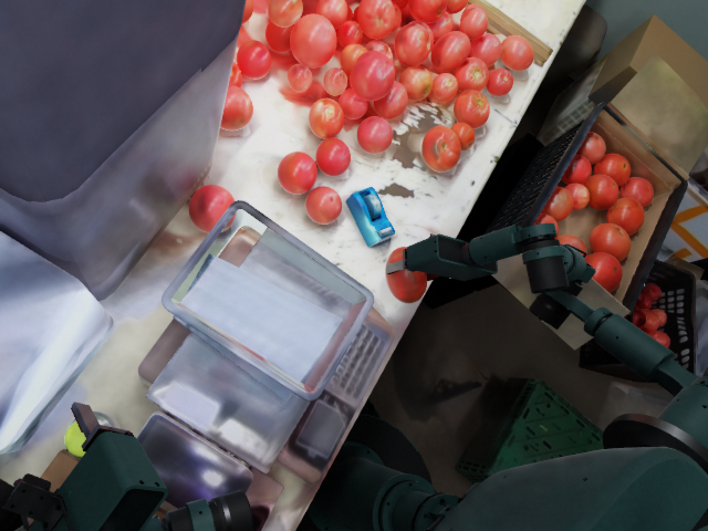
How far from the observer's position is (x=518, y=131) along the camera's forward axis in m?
2.377

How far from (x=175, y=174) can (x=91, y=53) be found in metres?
0.406

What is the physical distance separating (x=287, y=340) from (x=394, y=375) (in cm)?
111.1

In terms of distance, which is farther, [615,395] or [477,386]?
[615,395]

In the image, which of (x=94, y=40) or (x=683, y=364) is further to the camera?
(x=683, y=364)

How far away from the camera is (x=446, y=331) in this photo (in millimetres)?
1994

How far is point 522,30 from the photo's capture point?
4.404 ft

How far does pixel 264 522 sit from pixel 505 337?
1.436 m

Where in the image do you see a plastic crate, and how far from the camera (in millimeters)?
(541, 198), 1220 millimeters

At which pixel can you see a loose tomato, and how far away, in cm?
(438, 159), 111.2 cm

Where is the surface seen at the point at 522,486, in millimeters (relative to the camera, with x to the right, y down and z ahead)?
(229, 299, 709)

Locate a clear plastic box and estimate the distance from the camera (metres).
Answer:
(241, 320), 0.821 metres

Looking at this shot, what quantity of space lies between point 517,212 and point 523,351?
93.0 centimetres

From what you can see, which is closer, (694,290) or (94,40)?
(94,40)

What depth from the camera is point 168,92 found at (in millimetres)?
559

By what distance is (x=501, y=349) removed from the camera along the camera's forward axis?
2.055 m

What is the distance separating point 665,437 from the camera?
0.657m

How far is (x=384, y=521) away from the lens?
1.047 m

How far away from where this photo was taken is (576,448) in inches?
72.16

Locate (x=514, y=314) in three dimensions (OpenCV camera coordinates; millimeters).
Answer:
(651, 199, 2116)
